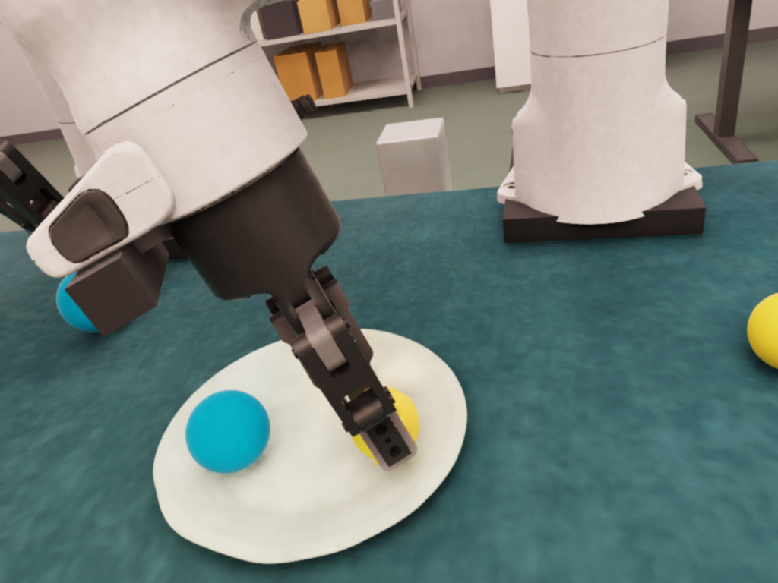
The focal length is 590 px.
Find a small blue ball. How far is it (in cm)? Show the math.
Pixel: (210, 428)
Edges: (185, 431), (270, 431)
Apparent span = 270 - 185 = 85 px
Actual span ≈ 4.9 cm
Depth = focal length * actual span / apparent span = 590 * 4.9 / 85 = 34.0 cm
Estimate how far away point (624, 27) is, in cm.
44.8
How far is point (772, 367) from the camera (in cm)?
36.7
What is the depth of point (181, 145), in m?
0.234
